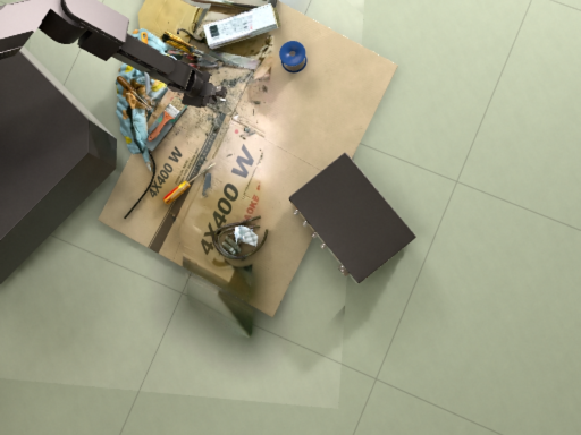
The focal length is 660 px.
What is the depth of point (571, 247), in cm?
182.4
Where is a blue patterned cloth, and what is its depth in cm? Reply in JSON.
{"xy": [135, 139], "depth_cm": 195.0}
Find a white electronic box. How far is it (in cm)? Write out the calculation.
Position in the image: (252, 19)
Edges: (200, 40), (277, 14)
Span in the image = sqrt((277 - 200)^2 + (40 - 14)^2) = 81 px
True span: about 24.0 cm
Distance = focal length * true span / span in the image = 660 * 24.0 / 81 = 195.6 cm
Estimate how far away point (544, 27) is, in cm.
190.7
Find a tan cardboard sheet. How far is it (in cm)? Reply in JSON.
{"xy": [161, 13], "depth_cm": 199.3}
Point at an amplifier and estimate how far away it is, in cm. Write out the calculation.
Position in the image: (367, 238)
Edges: (315, 176), (385, 262)
Span in the image = sqrt((385 - 315)^2 + (262 - 176)^2) = 111 px
True span: about 29.9 cm
Distance = focal length * true span / span in the image = 660 * 29.9 / 111 = 177.8 cm
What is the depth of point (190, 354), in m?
1.88
